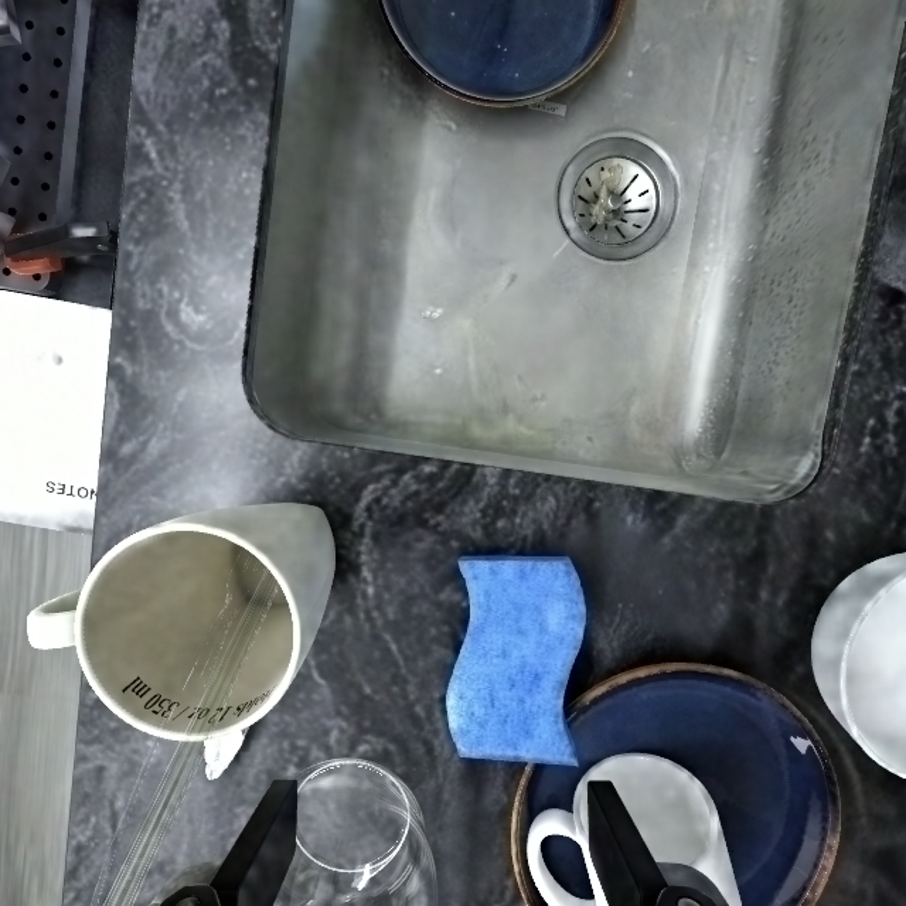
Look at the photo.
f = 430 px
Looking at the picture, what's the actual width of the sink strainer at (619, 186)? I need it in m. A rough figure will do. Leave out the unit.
0.08
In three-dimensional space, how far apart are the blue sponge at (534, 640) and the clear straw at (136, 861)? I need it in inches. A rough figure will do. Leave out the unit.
8
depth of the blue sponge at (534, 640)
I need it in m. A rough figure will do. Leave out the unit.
0.25
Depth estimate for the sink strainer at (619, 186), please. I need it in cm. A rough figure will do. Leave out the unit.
44
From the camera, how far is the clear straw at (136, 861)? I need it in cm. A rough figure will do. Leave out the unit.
14
